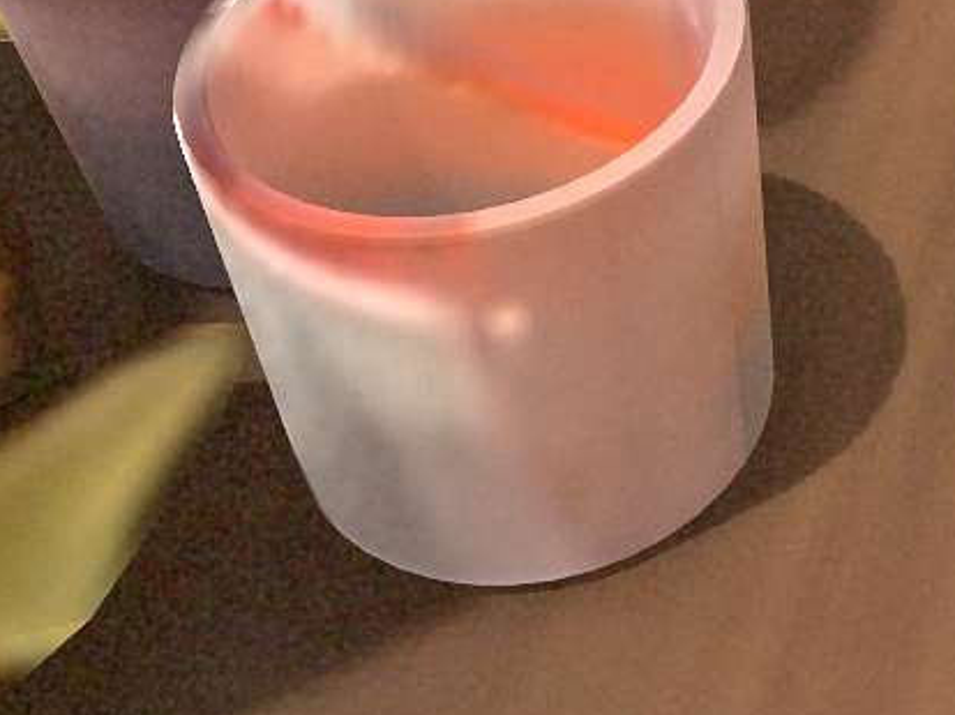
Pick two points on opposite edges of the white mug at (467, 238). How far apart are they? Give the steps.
Actual size ≈ 6.0 cm
Opposite edges: (247, 320), (756, 133)
Size in pixels = √((756 - 247)² + (320 - 133)²) = 542 px
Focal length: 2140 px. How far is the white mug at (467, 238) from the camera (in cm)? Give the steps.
Depth = focal length × actual size / size in pixels = 2140 × 6.0 / 542 = 23.7 cm
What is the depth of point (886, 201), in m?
0.302
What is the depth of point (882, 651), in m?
0.248
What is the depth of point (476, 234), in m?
0.216
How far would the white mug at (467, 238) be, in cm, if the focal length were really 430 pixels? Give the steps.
Depth = focal length × actual size / size in pixels = 430 × 6.0 / 542 = 4.8 cm
